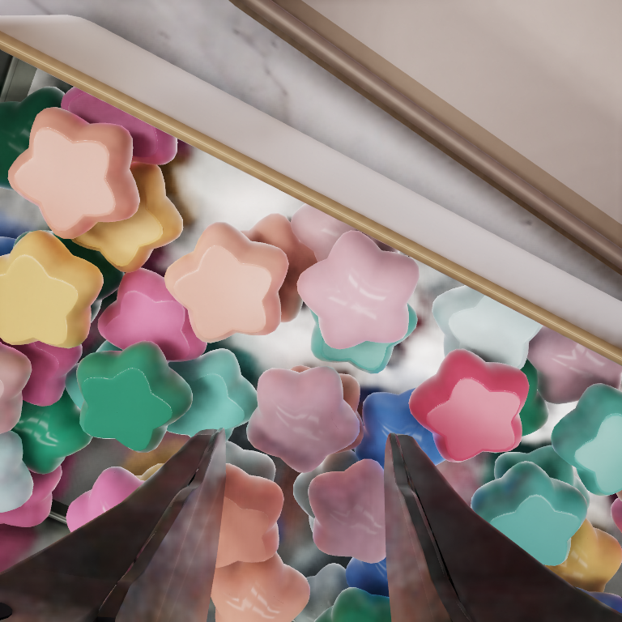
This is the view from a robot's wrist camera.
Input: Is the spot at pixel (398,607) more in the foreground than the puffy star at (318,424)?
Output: Yes
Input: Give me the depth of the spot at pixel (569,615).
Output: Approximately 0.072 meters.
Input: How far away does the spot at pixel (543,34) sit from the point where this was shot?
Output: Close to 0.145 meters.
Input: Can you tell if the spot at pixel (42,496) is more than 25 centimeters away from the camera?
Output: No
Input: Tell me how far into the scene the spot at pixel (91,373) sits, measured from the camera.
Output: Looks like 0.145 meters.
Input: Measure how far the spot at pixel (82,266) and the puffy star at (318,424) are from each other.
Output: Somewhere around 0.054 meters.
